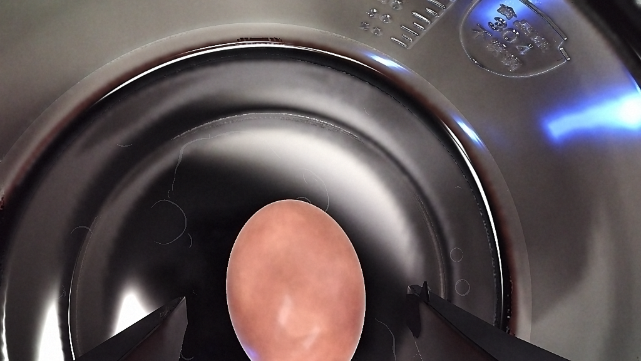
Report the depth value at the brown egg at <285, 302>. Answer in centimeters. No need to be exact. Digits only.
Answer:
11
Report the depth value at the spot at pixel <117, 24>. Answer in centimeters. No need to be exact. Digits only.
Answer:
12
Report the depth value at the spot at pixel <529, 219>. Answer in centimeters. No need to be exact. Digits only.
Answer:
15
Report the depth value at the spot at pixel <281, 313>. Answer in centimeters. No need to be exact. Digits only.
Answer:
11
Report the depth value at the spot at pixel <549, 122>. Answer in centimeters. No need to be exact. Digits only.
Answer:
13
